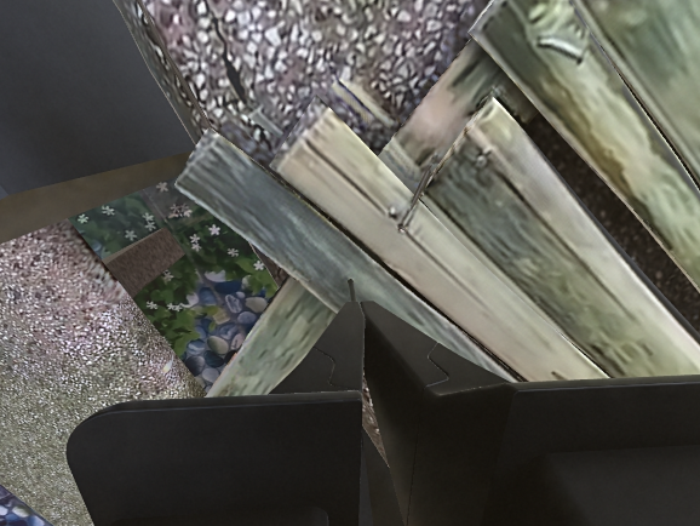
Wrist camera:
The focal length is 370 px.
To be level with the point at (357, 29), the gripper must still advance 5.7 cm.
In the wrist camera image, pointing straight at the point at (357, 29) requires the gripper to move up.
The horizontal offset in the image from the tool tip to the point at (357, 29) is 0.5 cm right.
